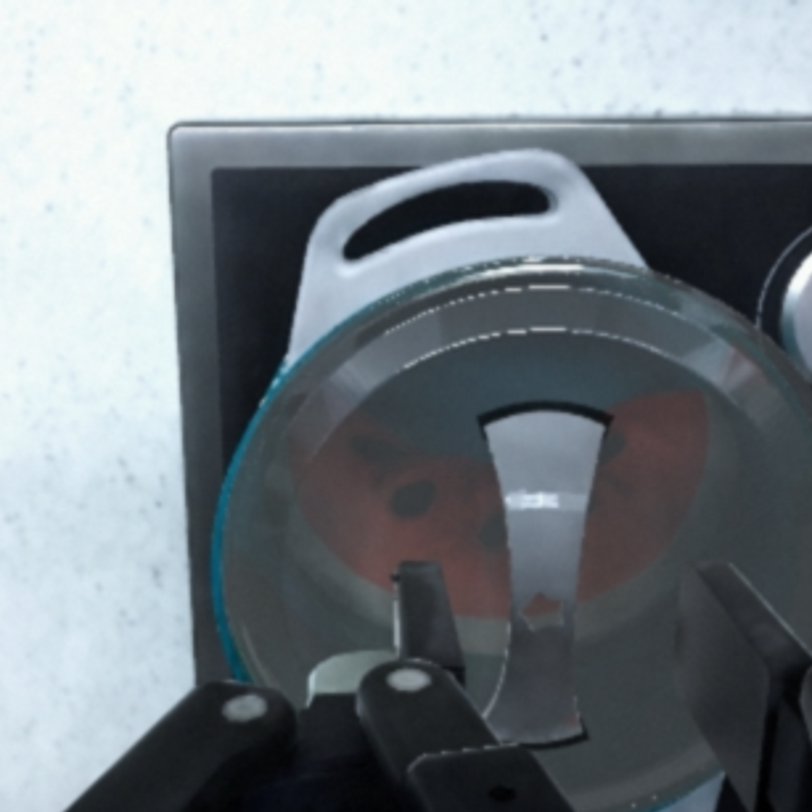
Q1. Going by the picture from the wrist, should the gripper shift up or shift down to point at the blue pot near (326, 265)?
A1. Up.

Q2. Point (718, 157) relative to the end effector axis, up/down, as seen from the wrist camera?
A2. Up 66 mm.

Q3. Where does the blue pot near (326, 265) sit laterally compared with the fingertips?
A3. Left 36 mm.

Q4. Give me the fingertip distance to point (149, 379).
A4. 141 mm.

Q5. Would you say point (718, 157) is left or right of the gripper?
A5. Right.

